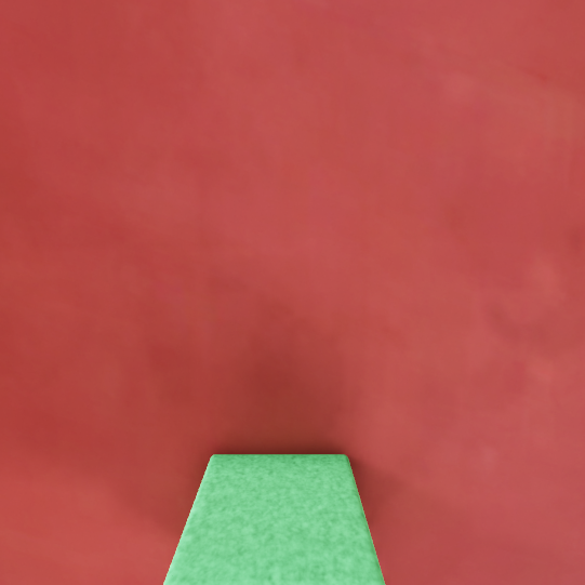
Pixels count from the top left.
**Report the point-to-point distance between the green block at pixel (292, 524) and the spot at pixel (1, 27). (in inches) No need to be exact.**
Somewhere around 7 in.

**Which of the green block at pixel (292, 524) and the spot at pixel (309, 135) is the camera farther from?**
The more distant is the spot at pixel (309, 135).

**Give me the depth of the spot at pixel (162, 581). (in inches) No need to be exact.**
Close to 5 in.

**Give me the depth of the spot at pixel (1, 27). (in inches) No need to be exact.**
Roughly 4 in from the viewpoint.

